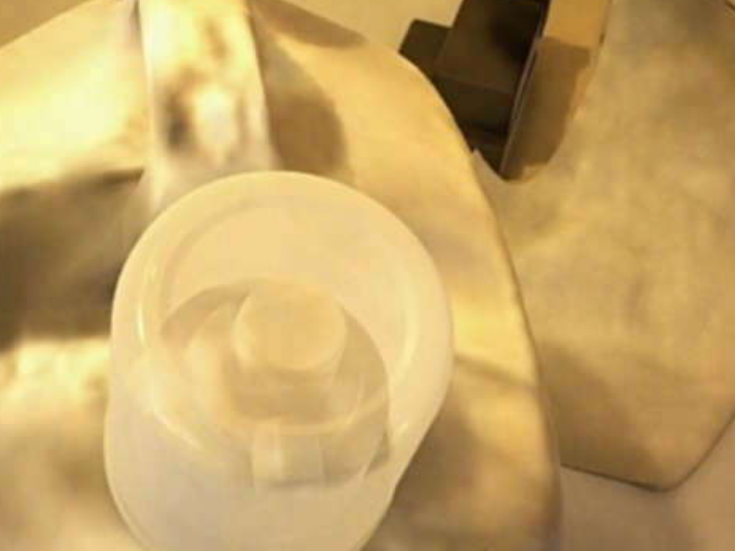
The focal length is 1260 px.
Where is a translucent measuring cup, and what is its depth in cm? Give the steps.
Position in the image: (292, 343)
Endpoints: (109, 361), (454, 361)
Span in pixels = 454 − 109 = 345 px
Physical span ≈ 6.0 cm
Distance from the camera = focal length × physical span ÷ span in pixels = 1260 × 6.0 ÷ 345 = 21.9 cm
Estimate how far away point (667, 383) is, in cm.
53.9
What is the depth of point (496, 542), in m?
0.29
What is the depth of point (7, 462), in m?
0.28
